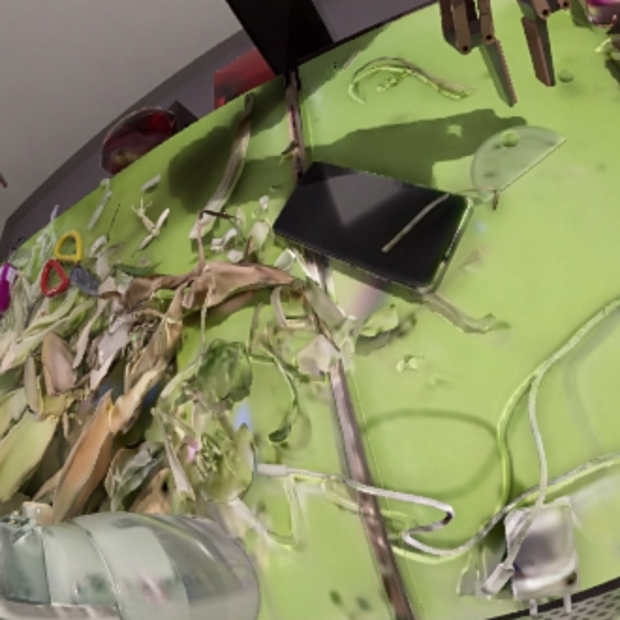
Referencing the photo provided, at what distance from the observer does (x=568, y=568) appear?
17.7 centimetres

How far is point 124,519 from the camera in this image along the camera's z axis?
0.257m

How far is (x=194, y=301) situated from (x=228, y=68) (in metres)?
1.324

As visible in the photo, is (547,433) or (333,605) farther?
(333,605)

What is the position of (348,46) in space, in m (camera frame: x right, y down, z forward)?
(0.036, -0.322, 0.464)

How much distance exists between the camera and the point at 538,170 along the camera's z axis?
28.6cm

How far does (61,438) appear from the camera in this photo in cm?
47.1

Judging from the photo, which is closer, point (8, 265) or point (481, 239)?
point (481, 239)

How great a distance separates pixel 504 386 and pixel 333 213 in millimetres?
192

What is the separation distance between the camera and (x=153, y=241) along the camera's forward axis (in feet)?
1.647

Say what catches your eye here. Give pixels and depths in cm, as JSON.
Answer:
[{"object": "translucent bottle", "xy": [147, 564], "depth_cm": 22.8}, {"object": "black phone", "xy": [310, 215], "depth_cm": 36.5}]

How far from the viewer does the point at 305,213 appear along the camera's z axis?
0.369 m

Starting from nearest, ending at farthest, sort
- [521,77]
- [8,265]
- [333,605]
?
[333,605], [521,77], [8,265]

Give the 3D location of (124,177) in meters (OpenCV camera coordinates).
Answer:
(-0.292, -0.181, 0.611)

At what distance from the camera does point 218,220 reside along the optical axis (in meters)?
0.452

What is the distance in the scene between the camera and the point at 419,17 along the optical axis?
1.389 ft

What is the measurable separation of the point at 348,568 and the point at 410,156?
331mm

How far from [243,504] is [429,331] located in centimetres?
19.2
